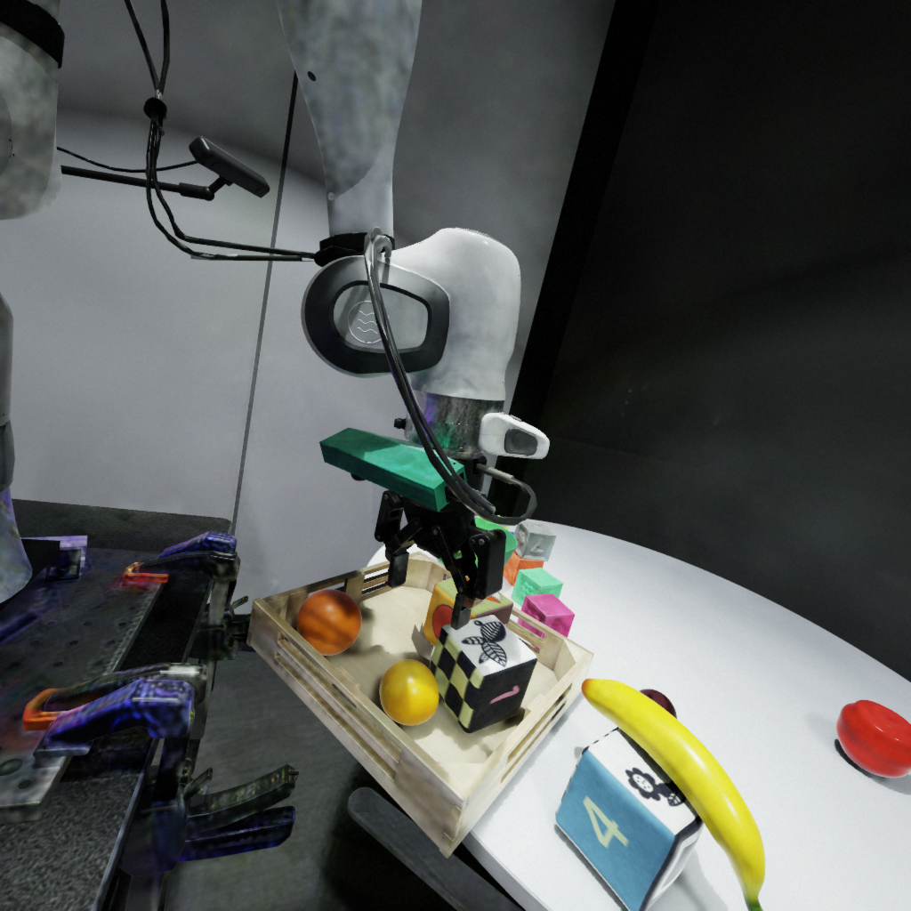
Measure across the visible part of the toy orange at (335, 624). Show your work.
True span ~ 7.3 cm
Endpoints: (307, 598), (354, 642)
Span in pixels = sqrt((354 - 307)**2 + (642 - 598)**2) = 64 px
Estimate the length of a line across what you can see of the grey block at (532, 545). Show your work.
True span ~ 7.1 cm
Endpoints: (531, 559), (536, 522)
Span in pixels = sqrt((536 - 531)**2 + (559 - 522)**2) = 37 px
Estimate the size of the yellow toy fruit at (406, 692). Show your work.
True span ~ 5.7 cm
Endpoints: (380, 692), (438, 692)
Span in pixels = 438 - 380 = 58 px
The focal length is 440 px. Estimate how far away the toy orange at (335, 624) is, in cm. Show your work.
Depth = focal length * true span / span in pixels = 440 * 7.3 / 64 = 50.2 cm
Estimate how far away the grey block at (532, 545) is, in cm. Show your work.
Depth = focal length * true span / span in pixels = 440 * 7.1 / 37 = 84.4 cm
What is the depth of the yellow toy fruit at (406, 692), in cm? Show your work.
Depth = focal length * true span / span in pixels = 440 * 5.7 / 58 = 43.2 cm
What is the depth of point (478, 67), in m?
1.41
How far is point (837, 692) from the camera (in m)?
0.70
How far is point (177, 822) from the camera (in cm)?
30.8
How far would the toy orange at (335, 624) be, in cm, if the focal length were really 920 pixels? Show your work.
Depth = focal length * true span / span in pixels = 920 * 7.3 / 64 = 104.9 cm
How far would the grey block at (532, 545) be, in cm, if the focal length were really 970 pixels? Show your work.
Depth = focal length * true span / span in pixels = 970 * 7.1 / 37 = 186.1 cm
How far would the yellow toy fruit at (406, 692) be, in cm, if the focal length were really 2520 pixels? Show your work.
Depth = focal length * true span / span in pixels = 2520 * 5.7 / 58 = 247.7 cm
